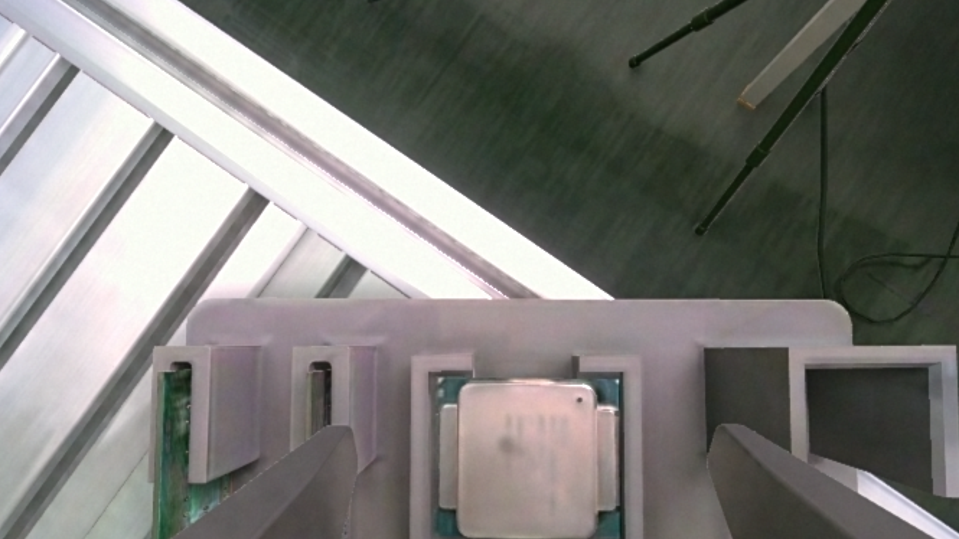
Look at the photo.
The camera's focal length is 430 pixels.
> How far does the camera sit from the tripod located at x=802, y=98?
(A) 66.6cm
(B) 20.3cm
(C) 36.8cm
(D) 11.2cm
A
> How far does the camera sit from the silver cpu located at x=540, y=447?
(A) 6.3cm
(B) 21.8cm
(C) 11.8cm
(D) 40.3cm
C
> How much is the width of the silver cpu located at x=540, y=447?
(A) 2.3cm
(B) 1.5cm
(C) 5.2cm
(D) 3.4cm
C
> What's the as-the-crow-flies distance from the tripod located at x=802, y=98 to the silver cpu located at x=540, y=447?
(A) 169.0cm
(B) 81.3cm
(C) 117.2cm
B
